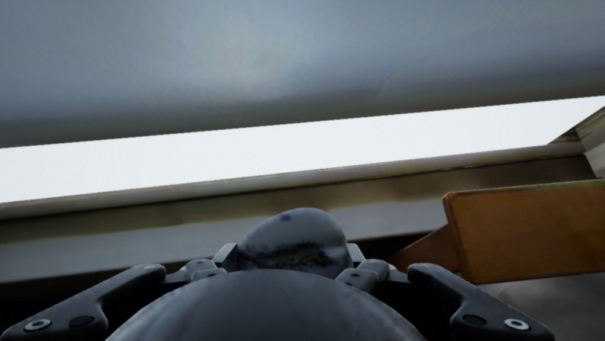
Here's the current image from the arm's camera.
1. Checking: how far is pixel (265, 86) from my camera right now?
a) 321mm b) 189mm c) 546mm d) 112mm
b)
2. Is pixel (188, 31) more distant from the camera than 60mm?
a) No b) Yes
b)
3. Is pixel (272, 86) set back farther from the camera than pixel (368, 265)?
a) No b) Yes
b)
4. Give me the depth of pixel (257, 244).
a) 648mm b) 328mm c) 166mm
c)
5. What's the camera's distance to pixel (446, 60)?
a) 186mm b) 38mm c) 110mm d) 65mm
a)
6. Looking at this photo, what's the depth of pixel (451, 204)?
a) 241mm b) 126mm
a)
